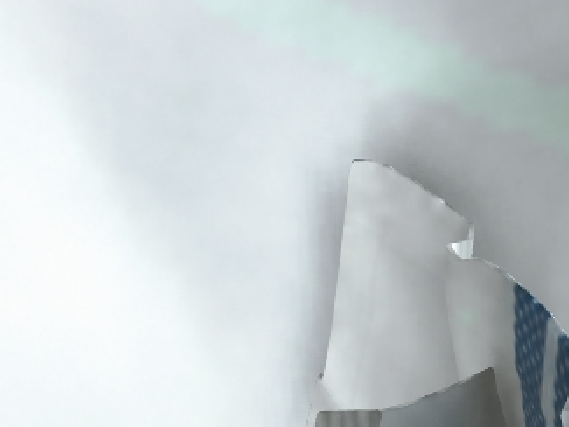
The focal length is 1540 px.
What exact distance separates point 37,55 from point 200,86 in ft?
0.074

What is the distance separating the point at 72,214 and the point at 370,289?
44mm

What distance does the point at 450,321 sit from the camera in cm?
19.2

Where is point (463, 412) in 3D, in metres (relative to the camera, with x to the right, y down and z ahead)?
(0.020, 0.022, 0.169)

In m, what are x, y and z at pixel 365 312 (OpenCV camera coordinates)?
(0.011, 0.014, 0.211)

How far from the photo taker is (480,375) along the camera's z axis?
0.564ft

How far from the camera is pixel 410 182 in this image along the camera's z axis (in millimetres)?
200

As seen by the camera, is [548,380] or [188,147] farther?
[188,147]

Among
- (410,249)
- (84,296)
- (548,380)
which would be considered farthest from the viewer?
(84,296)

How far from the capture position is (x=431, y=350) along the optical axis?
0.662 feet

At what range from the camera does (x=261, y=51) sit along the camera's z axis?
0.692 ft

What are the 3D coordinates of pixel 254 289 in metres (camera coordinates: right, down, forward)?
(-0.004, 0.011, 0.223)

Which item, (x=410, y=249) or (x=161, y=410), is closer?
(x=410, y=249)

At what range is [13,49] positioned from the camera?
8.28 inches

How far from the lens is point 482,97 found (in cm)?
21.3

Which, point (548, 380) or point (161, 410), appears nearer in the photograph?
point (548, 380)

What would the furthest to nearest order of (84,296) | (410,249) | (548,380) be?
(84,296) → (410,249) → (548,380)

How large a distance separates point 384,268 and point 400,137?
2.1 centimetres

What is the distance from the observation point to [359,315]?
21.2 cm

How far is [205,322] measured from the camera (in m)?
0.225

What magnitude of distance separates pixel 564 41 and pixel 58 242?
76mm

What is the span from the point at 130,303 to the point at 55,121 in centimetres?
2.9

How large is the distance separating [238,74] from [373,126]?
20 mm
